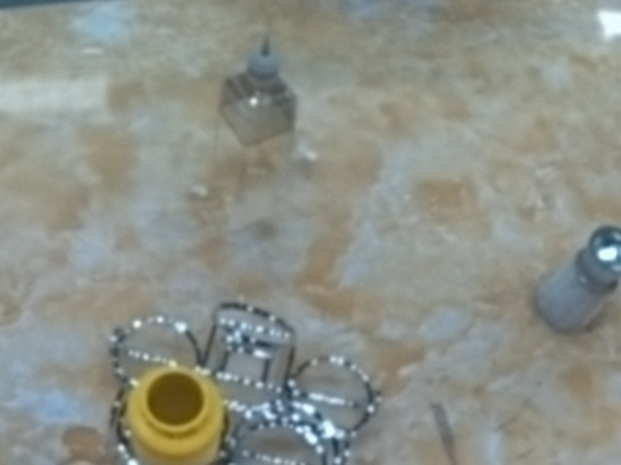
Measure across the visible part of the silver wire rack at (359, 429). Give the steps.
True span ≈ 15.0 cm
Opposite edges: (114, 378), (360, 434)
Span in pixels = √((360 − 114)² + (434 − 378)²) = 252 px
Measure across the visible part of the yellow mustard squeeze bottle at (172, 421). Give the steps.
True span ≈ 4.4 cm
Opposite edges: (128, 421), (222, 421)
Span in pixels = 222 − 128 = 94 px
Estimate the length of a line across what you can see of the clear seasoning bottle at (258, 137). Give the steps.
True span ≈ 5.7 cm
Opposite edges: (214, 132), (291, 142)
Span in pixels = √((291 − 214)² + (142 − 132)²) = 78 px
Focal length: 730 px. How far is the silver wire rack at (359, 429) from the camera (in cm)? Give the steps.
Depth = focal length × true span ÷ span in pixels = 730 × 15.0 ÷ 252 = 43.5 cm
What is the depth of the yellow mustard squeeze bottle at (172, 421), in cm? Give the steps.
Depth = focal length × true span ÷ span in pixels = 730 × 4.4 ÷ 94 = 34.2 cm
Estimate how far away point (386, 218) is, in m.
0.542
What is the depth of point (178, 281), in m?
0.498
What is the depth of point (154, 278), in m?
0.498
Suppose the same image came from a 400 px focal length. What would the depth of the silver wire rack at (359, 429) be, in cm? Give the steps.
Depth = focal length × true span ÷ span in pixels = 400 × 15.0 ÷ 252 = 23.8 cm
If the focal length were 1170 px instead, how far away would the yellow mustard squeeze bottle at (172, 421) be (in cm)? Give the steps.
Depth = focal length × true span ÷ span in pixels = 1170 × 4.4 ÷ 94 = 54.8 cm
